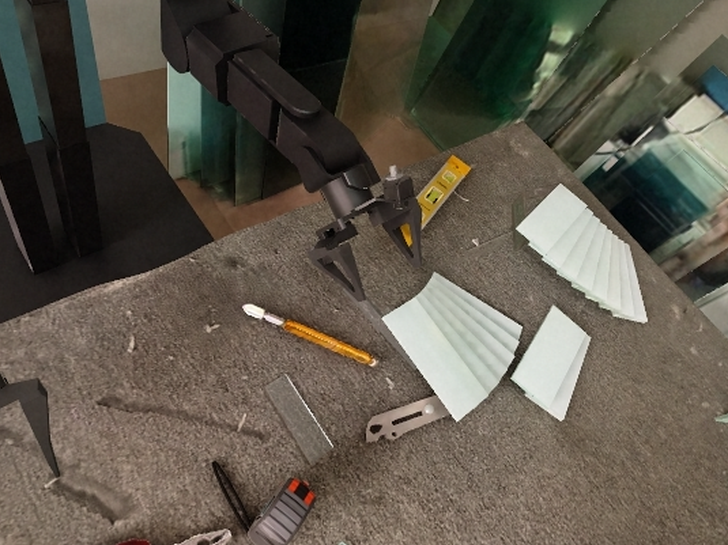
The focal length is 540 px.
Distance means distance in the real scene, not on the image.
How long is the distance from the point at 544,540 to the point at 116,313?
0.573 metres

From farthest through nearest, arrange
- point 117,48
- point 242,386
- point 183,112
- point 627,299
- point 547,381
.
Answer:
1. point 117,48
2. point 183,112
3. point 627,299
4. point 547,381
5. point 242,386

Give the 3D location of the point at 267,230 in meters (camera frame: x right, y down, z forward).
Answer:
(-0.135, -0.059, 0.739)

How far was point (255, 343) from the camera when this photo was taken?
653 mm

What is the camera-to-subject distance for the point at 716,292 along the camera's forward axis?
61.95 inches

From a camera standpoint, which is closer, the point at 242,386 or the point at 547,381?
the point at 242,386

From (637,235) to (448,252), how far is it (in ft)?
3.486

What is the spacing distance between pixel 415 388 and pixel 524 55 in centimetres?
149.1

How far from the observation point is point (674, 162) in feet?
4.932

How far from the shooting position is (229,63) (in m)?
0.695

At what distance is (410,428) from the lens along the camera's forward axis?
0.658m

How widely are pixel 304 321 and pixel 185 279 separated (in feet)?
0.518

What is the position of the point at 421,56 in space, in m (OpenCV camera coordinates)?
(0.249, -0.952, 2.341)

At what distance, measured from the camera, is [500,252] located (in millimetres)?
866

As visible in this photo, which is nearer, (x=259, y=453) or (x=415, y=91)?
(x=259, y=453)

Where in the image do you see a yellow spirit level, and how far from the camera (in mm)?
(459,169), 906 mm

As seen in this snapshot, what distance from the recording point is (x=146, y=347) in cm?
60.7

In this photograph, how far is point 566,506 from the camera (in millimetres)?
686
